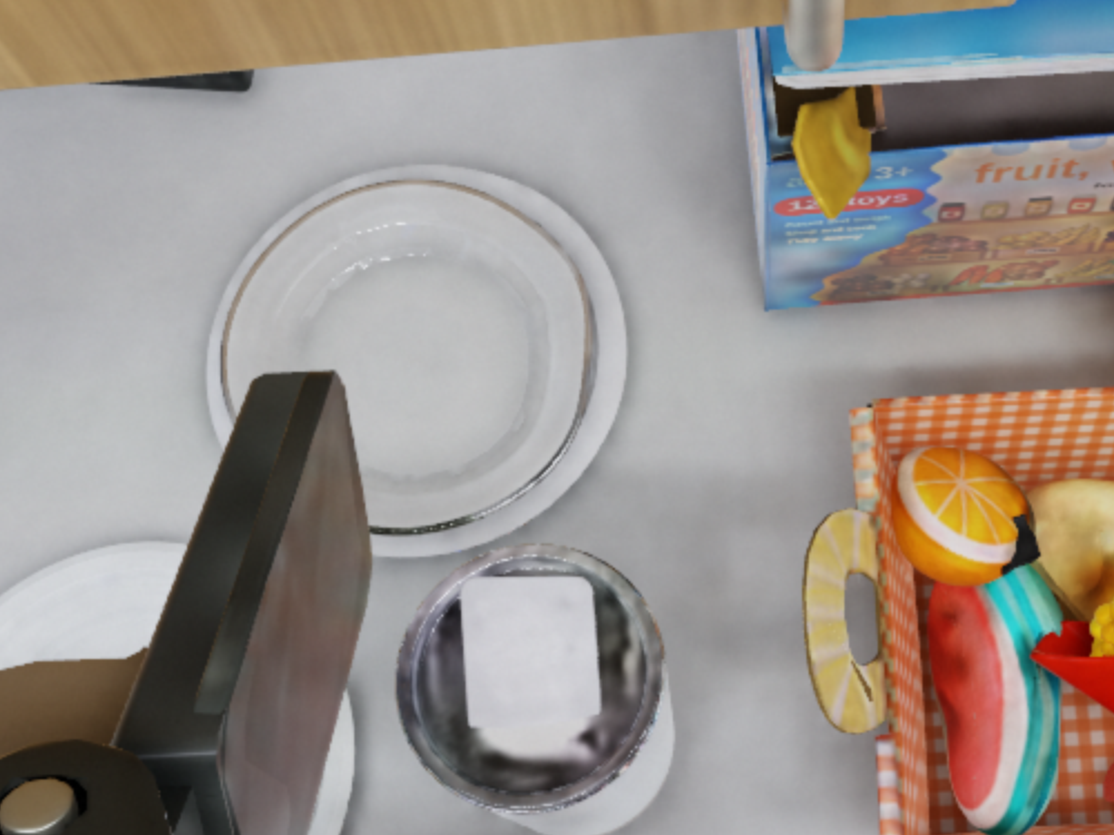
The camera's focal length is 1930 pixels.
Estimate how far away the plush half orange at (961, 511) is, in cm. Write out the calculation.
Actual size ≈ 5.6 cm
Opposite edges: (953, 447), (972, 585)
Apparent size = √((972 - 953)² + (585 - 447)²) = 139 px
Distance from the camera = focal length × actual size / apparent size = 1930 × 5.6 / 139 = 77.8 cm
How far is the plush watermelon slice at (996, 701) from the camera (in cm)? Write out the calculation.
Actual size ≈ 5.1 cm
Opposite edges: (935, 701), (1062, 701)
Apparent size = 1062 - 935 = 127 px
Distance from the camera = focal length × actual size / apparent size = 1930 × 5.1 / 127 = 77.5 cm
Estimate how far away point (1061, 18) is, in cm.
65.1
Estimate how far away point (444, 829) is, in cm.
76.9
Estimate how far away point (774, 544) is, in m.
0.81
